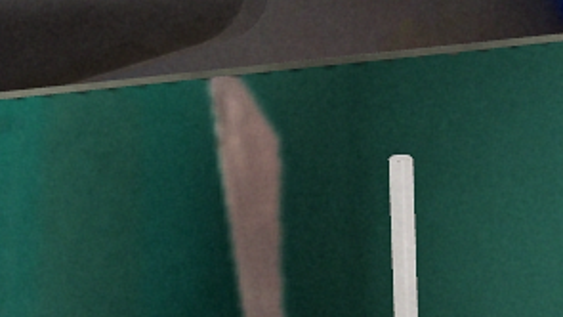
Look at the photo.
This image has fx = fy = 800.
Pixel x=98, y=48 sits 71 centimeters from the camera.
Pixel x=73, y=31 sits 71 centimeters from the camera.
Pixel x=411, y=249 sits 15 centimeters from the camera.
Pixel x=46, y=77 sits 72 centimeters from the camera.
Pixel x=0, y=37 sits 71 centimeters from the camera.
